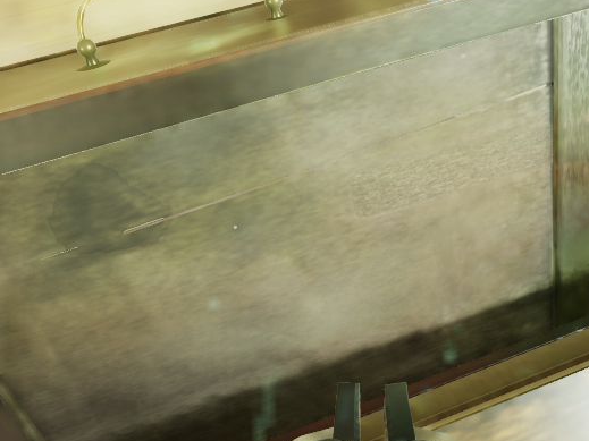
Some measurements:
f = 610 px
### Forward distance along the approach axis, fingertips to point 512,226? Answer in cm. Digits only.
27.6

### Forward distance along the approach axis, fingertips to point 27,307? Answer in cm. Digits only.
17.4

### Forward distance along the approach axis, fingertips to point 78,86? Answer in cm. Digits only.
9.0

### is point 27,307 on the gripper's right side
no

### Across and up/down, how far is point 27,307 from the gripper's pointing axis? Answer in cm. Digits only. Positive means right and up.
(-20.4, -2.1)

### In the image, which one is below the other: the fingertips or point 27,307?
the fingertips

